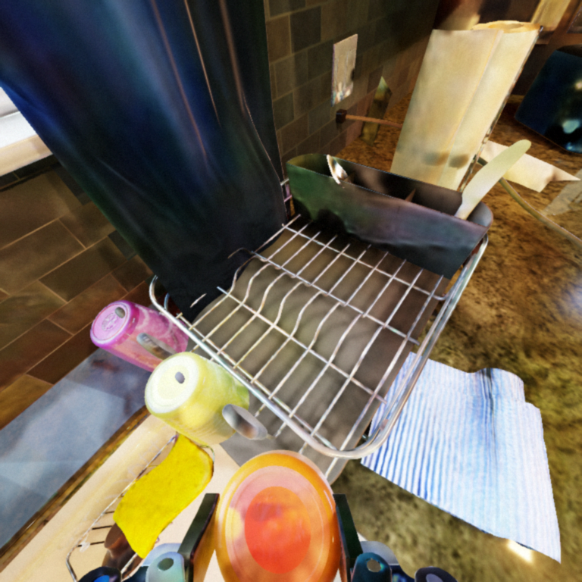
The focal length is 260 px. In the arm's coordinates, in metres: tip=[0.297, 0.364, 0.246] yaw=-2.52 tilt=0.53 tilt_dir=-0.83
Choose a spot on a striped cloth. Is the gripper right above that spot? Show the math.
Striped cloth: pixel (474, 442)
Where the gripper would land: (298, 496)
Offset right in the picture: about 0.203 m
Offset up in the picture: about 0.048 m
Picture right, in the arm's axes = (cos(yaw), sin(yaw)) = (cos(-2.52), sin(-2.52)) = (-0.813, -0.582)
Picture up, in the arm's axes = (-sin(yaw), cos(yaw)) = (0.582, -0.813)
Move = offset right * picture right + offset up * picture up = 0.203 * (-0.813, -0.582) + 0.048 * (0.582, -0.813) = (-0.137, -0.157) m
Target = tip + move = (0.297, 0.364) + (-0.137, -0.157) = (0.160, 0.207) m
Length of the move = sqrt((-0.137)^2 + (-0.157)^2) = 0.208 m
Lined up (within 0.02 m)? 0.208 >= 0.02, so no
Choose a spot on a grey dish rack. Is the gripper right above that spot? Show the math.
Grey dish rack: pixel (354, 328)
Where the gripper would land: (298, 496)
Offset right in the picture: about 0.088 m
Offset up in the picture: about 0.188 m
Picture right, in the arm's axes = (cos(yaw), sin(yaw)) = (cos(-2.52), sin(-2.52)) = (-0.813, -0.582)
Picture up, in the arm's axes = (-sin(yaw), cos(yaw)) = (0.582, -0.813)
Move = offset right * picture right + offset up * picture up = 0.088 * (-0.813, -0.582) + 0.188 * (0.582, -0.813) = (0.038, -0.204) m
Target = tip + move = (0.297, 0.364) + (0.038, -0.204) = (0.335, 0.160) m
Length of the move = sqrt(0.038^2 + (-0.204)^2) = 0.208 m
Lined up (within 0.02 m)? 0.208 >= 0.02, so no
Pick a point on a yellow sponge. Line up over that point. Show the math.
Yellow sponge: pixel (192, 466)
Where the gripper would land: (298, 496)
Offset right in the picture: about -0.143 m
Offset up in the picture: about 0.032 m
Picture right, in the arm's axes = (cos(yaw), sin(yaw)) = (cos(-2.52), sin(-2.52)) = (-0.813, -0.582)
Picture up, in the arm's axes = (-sin(yaw), cos(yaw)) = (0.582, -0.813)
Move = offset right * picture right + offset up * picture up = -0.143 * (-0.813, -0.582) + 0.032 * (0.582, -0.813) = (0.135, 0.057) m
Target = tip + move = (0.297, 0.364) + (0.135, 0.057) = (0.432, 0.421) m
Length of the move = sqrt(0.135^2 + 0.057^2) = 0.147 m
Lined up before the move (within 0.02 m)? 0.147 >= 0.02, so no
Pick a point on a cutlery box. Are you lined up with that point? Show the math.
Cutlery box: pixel (378, 204)
Where the gripper would land: (298, 496)
Offset right in the picture: about 0.131 m
Offset up in the picture: about 0.328 m
Picture right, in the arm's axes = (cos(yaw), sin(yaw)) = (cos(-2.52), sin(-2.52)) = (-0.813, -0.582)
Picture up, in the arm's axes = (-sin(yaw), cos(yaw)) = (0.582, -0.813)
Move = offset right * picture right + offset up * picture up = 0.131 * (-0.813, -0.582) + 0.328 * (0.582, -0.813) = (0.084, -0.343) m
Target = tip + move = (0.297, 0.364) + (0.084, -0.343) = (0.381, 0.021) m
Length of the move = sqrt(0.084^2 + (-0.343)^2) = 0.353 m
Lined up (within 0.02 m)? 0.353 >= 0.02, so no
